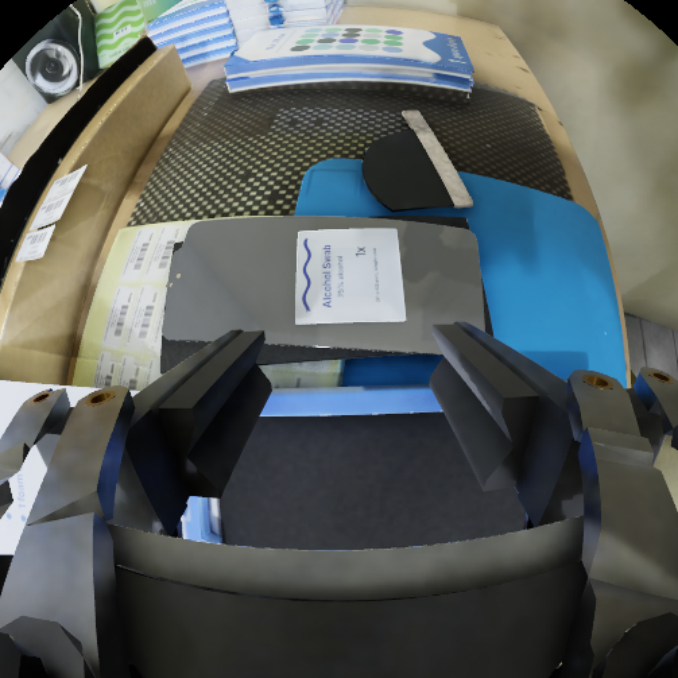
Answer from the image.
Operator: i need the depth for the glossy grey rectangular sheet seen at 217,271
a) 16.0 cm
b) 7.5 cm
Robot: a
Operator: Guess how far the white alcohol swab packet seen at 329,268 is from the lens.
a) 15.4 cm
b) 8.5 cm
Robot: a
Operator: Does the brown divider board seen at 119,134 appear closer to the camera than the black rectangular sheet seen at 275,356 in this picture?
a) Yes
b) No
Robot: b
Operator: Give me the direct distance from the black rectangular sheet seen at 275,356 to the white alcohol swab packet seen at 329,268.
a) 5.0 cm
b) 7.9 cm
c) 3.1 cm
Robot: a
Operator: Need depth of pixel 20,516 from the camera.
a) 3.2 cm
b) 8.4 cm
c) 2.0 cm
d) 5.2 cm
Robot: b
Operator: Could you tell me how far apart pixel 22,410 and pixel 545,224 really are?
a) 7.1 cm
b) 13.3 cm
c) 25.0 cm
d) 46.9 cm
Robot: c
Operator: Pick the farther one: pixel 545,224 or pixel 496,374.
a) pixel 496,374
b) pixel 545,224
Robot: b
